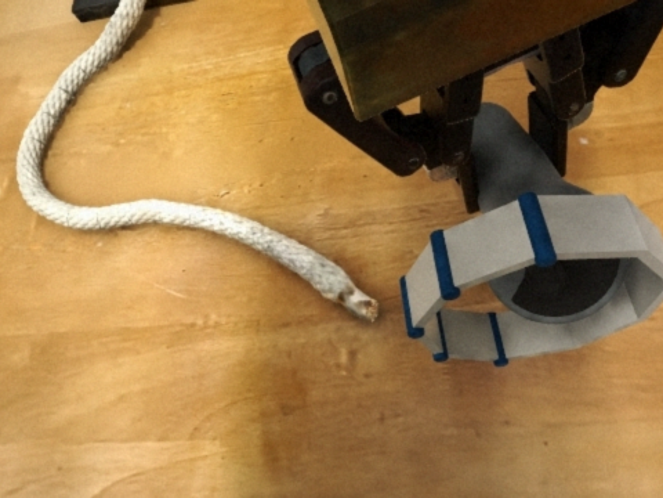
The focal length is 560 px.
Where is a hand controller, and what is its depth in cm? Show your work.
Pixel: (596, 288)
Endpoints: (461, 359), (584, 189)
Apparent span = √((584 − 461)² + (359 − 189)²) = 210 px
Actual span ≈ 7.9 cm
Distance = focal length × actual span ÷ apparent span = 560 × 7.9 ÷ 210 = 21.1 cm
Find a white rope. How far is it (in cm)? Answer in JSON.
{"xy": [28, 163], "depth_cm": 45.1}
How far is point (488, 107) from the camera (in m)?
0.246
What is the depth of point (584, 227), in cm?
16.1
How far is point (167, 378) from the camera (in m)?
0.367
